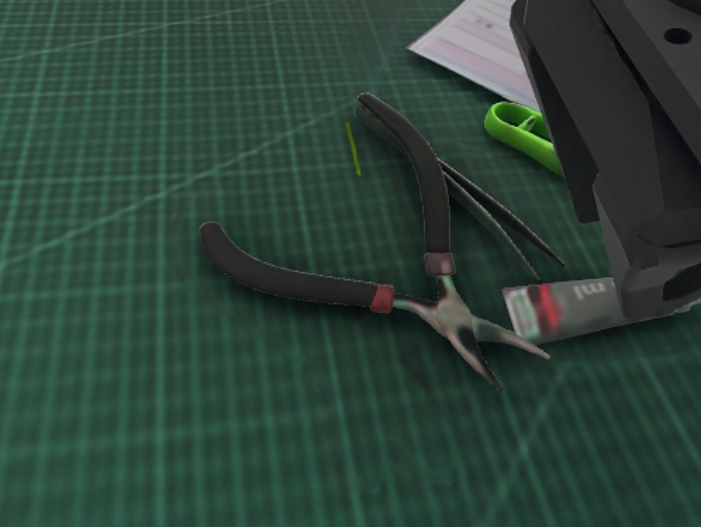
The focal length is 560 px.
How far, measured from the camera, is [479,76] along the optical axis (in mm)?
257

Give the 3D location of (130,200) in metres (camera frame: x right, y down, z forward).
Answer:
(-0.080, -0.023, 0.202)

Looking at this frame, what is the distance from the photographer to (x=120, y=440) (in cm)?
15.2

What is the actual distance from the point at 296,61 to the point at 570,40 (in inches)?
6.61

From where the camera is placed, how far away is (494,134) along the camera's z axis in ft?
0.778

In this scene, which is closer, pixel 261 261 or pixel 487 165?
pixel 261 261

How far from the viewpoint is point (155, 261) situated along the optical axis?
188mm

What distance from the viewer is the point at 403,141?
21.7cm

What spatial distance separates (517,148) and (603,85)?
0.430 ft

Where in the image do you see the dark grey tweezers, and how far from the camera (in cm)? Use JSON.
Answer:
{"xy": [465, 192], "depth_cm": 21.0}

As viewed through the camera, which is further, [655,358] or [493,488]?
[655,358]

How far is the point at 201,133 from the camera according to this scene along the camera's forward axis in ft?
0.744

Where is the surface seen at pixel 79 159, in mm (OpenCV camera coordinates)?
(-102, -39, 211)

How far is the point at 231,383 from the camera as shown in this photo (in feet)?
0.542

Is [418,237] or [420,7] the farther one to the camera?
[420,7]

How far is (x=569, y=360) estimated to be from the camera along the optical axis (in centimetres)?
18.0

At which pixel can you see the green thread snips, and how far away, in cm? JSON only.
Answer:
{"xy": [510, 135], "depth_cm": 23.3}

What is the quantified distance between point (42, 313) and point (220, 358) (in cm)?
5.7

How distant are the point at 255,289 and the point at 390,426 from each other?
2.37 inches
